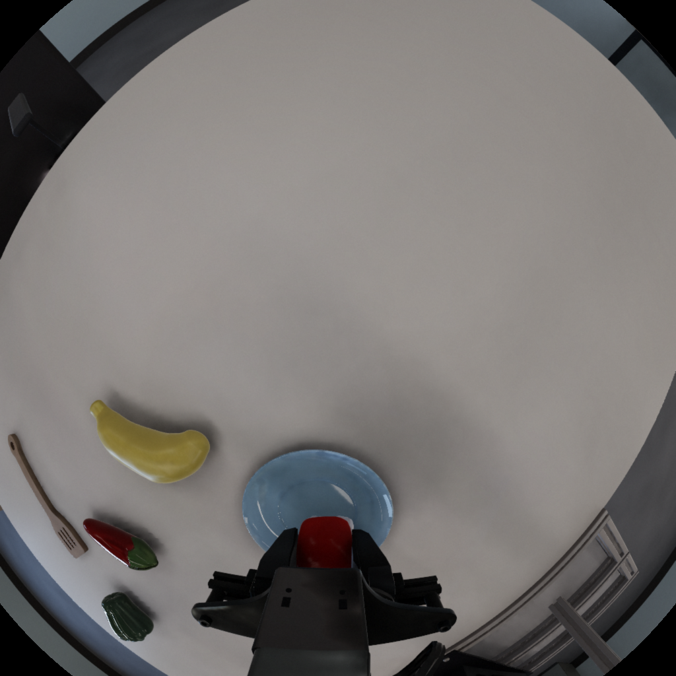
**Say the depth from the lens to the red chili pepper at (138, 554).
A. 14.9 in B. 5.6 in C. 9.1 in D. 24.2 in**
B.

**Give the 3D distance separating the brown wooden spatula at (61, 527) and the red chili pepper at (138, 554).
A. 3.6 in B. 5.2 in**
B.

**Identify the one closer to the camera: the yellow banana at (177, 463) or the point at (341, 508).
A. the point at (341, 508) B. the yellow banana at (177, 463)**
B.

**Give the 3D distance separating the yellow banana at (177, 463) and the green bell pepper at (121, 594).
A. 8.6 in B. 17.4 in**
A.

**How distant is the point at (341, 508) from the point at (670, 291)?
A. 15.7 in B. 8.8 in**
A.

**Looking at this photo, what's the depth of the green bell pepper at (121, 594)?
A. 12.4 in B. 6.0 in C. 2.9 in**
B.

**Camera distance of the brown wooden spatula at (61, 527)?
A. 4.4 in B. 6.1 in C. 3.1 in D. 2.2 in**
B.

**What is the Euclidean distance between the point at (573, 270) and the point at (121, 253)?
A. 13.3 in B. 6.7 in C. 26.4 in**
A.

